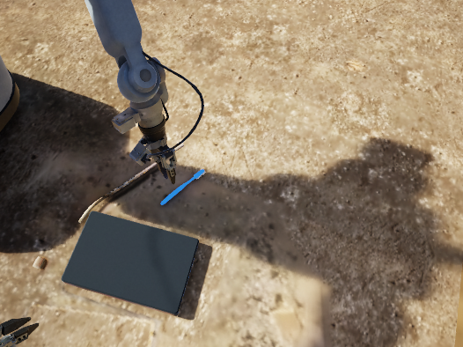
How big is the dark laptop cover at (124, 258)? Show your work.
Real span ≈ 31.1 cm
Endpoints: (75, 244), (188, 277)
Span in pixels = √((188 − 75)² + (277 − 244)²) = 118 px
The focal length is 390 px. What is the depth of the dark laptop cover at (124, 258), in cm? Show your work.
Depth = focal length × real span / span in pixels = 390 × 31.1 / 118 = 102.8 cm
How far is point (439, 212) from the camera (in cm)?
111.9
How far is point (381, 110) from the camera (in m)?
1.285
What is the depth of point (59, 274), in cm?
102.9
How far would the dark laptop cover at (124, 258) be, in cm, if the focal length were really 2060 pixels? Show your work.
Depth = focal length × real span / span in pixels = 2060 × 31.1 / 118 = 542.9 cm
